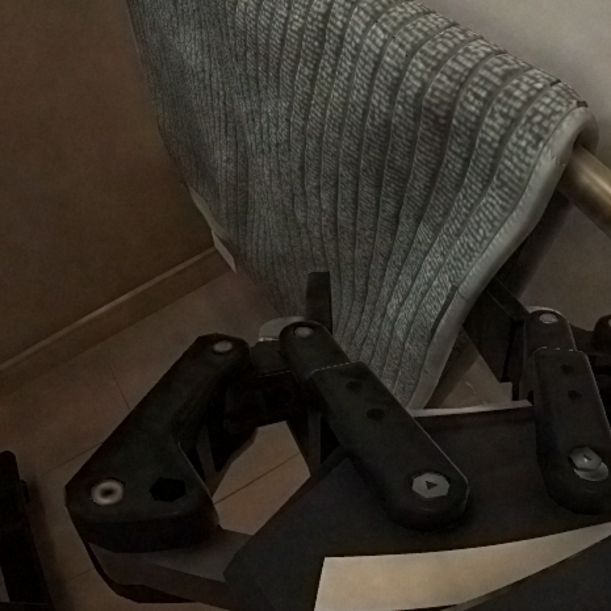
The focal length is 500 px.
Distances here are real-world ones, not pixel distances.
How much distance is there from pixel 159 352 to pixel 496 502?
925mm

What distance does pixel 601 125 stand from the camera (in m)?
0.115

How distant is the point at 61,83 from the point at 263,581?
2.052 ft

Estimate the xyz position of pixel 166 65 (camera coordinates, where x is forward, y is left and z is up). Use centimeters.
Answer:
(35.7, 11.3, 18.8)

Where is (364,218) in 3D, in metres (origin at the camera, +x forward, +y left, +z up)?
(0.184, -0.022, 0.032)

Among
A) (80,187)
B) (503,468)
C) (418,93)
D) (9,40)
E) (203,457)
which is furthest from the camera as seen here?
(80,187)

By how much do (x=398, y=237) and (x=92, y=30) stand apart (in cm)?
51.8

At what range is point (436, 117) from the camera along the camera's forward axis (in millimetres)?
121

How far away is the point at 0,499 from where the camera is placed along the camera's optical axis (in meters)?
0.683

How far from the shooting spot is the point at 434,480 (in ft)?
0.222

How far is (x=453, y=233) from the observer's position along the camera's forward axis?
141 millimetres

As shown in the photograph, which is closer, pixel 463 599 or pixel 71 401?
pixel 463 599

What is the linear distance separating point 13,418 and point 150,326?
1.134 feet

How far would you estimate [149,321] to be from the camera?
97.3 centimetres

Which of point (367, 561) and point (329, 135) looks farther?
point (329, 135)

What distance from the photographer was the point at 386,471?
0.071 meters

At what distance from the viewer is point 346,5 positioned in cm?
13.0
